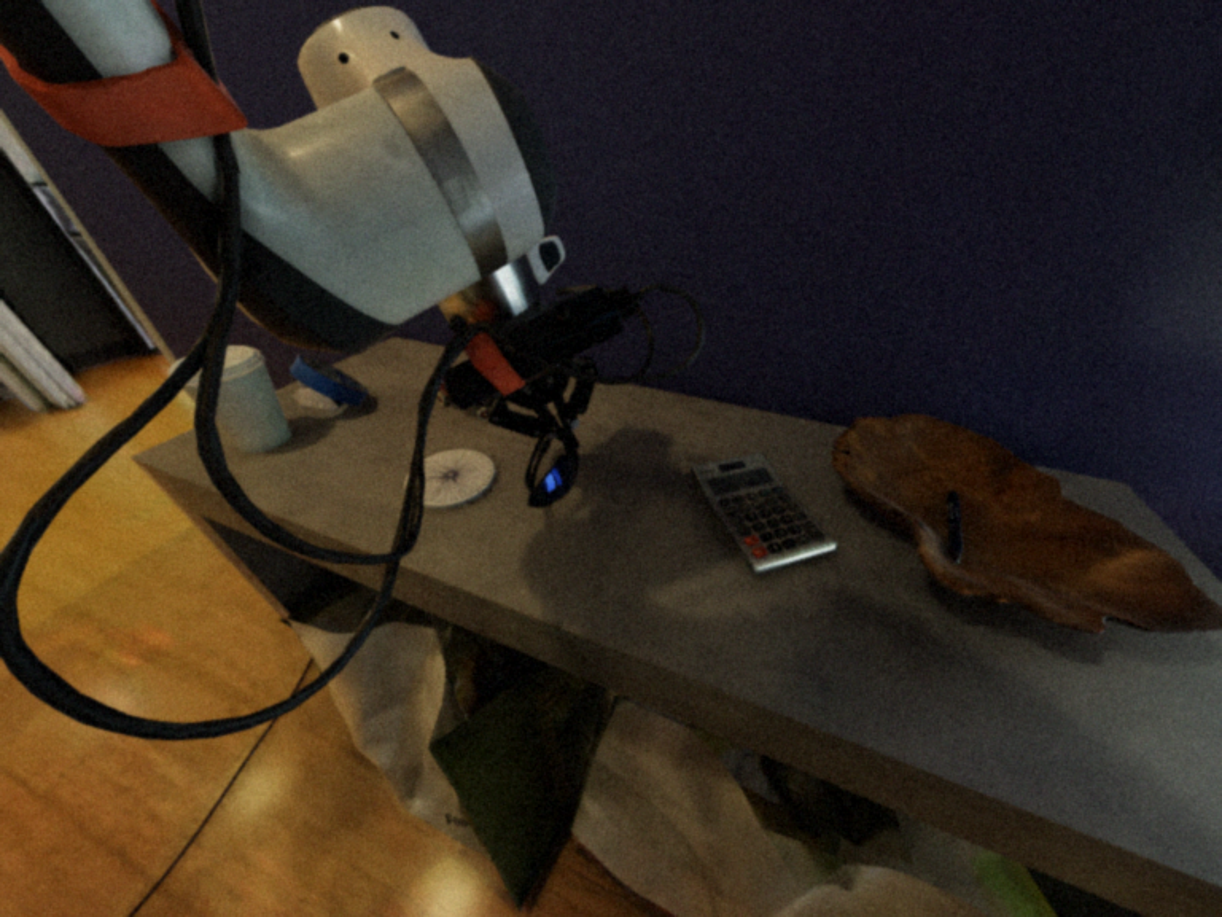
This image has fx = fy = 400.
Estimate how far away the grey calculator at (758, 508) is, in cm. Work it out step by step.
Physical size ≈ 14.3 cm
Edge pixels: (724, 460), (798, 564)
Size in pixels = √((798 - 724)² + (564 - 460)²) = 128 px
Distance from the camera = focal length × physical size / size in pixels = 400 × 14.3 / 128 = 44.7 cm
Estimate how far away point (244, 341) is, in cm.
100.6
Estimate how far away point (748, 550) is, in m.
0.398
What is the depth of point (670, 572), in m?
0.389
